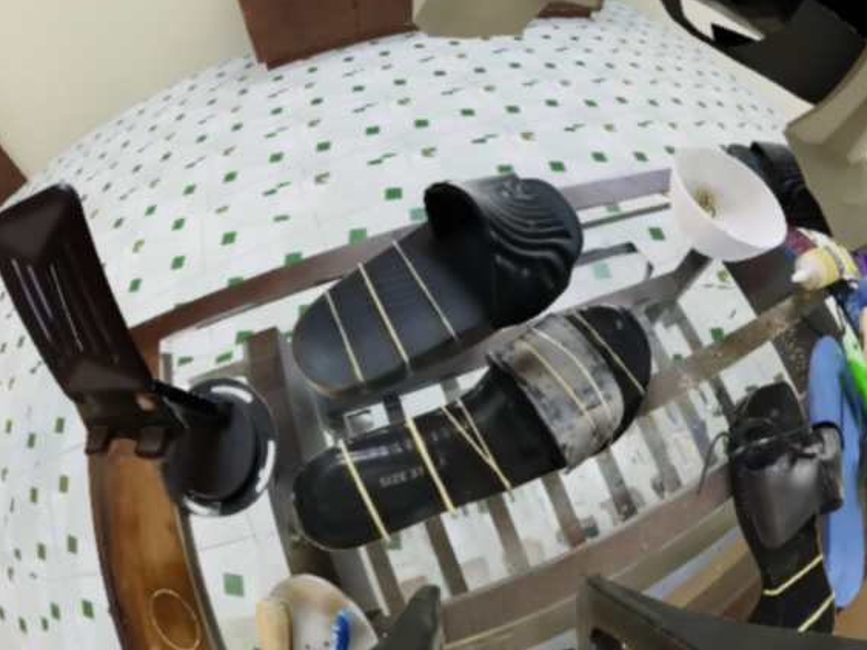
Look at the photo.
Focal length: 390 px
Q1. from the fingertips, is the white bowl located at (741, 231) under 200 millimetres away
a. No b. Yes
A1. a.

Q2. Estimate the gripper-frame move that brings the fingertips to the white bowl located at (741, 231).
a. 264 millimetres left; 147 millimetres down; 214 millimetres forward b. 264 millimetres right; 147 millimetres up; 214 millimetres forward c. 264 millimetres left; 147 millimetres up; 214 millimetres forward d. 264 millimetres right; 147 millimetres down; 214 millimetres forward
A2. b.

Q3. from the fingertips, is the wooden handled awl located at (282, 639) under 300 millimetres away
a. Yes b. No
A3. a.

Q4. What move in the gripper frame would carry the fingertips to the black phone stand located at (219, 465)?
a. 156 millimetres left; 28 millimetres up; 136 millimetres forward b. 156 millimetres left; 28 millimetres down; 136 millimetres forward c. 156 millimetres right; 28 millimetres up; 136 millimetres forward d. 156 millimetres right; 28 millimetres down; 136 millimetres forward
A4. b.

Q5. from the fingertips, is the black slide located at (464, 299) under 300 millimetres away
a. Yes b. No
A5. a.

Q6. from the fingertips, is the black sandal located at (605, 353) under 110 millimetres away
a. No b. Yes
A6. a.

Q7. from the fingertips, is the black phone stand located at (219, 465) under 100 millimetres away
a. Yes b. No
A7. b.

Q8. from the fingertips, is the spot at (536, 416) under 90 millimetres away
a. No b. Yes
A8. a.

